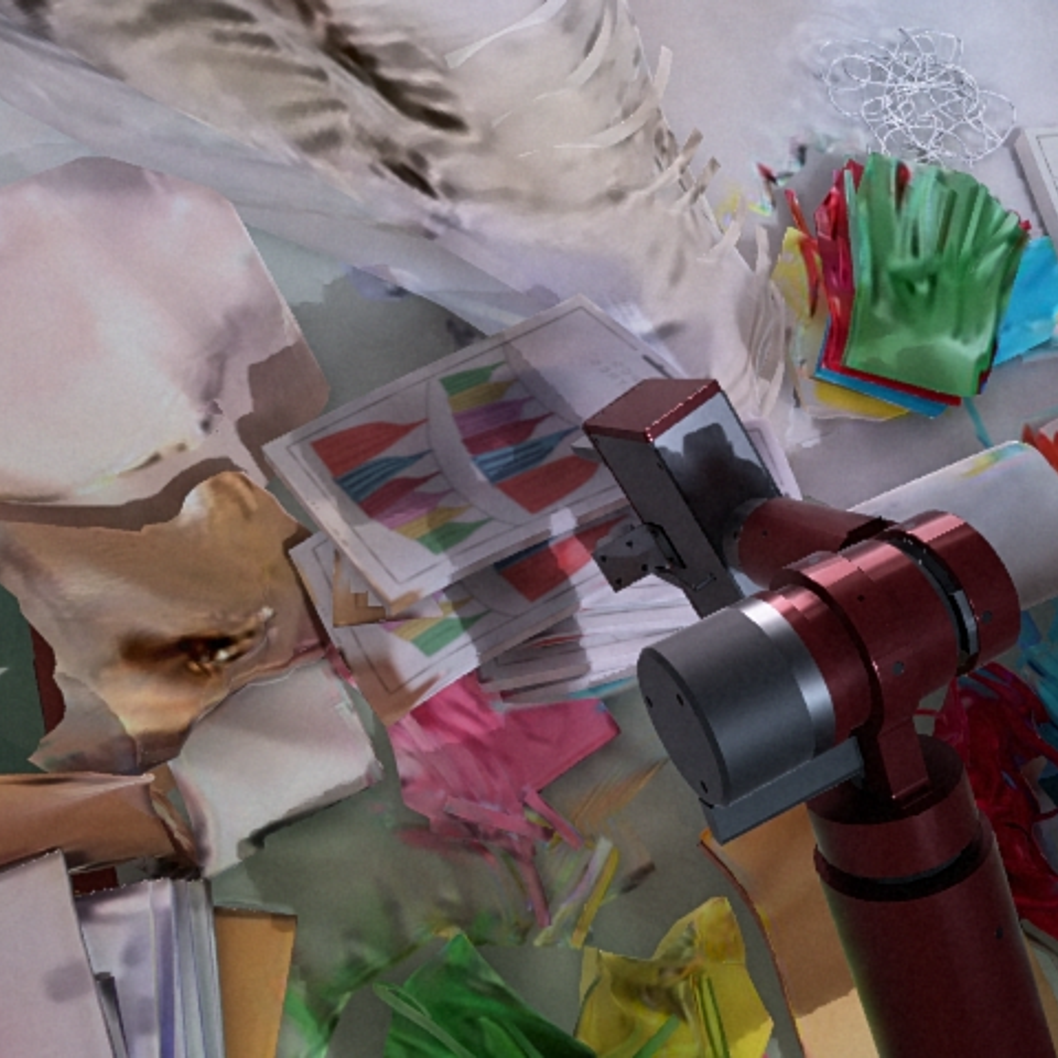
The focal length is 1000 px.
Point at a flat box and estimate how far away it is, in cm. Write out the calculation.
Position in the image: (525, 397)
Endpoints: (322, 531), (673, 366)
Size in the image = sqrt((673 - 322)^2 + (531 - 366)^2) = 388 px
True size ≈ 25.8 cm
Depth = focal length * true size / size in the image = 1000 * 25.8 / 388 = 66.5 cm
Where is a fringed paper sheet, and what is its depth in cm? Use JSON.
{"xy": [964, 267], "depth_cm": 88.5}
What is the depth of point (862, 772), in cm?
34.8
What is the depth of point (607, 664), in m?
0.71
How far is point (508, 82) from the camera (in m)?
0.84
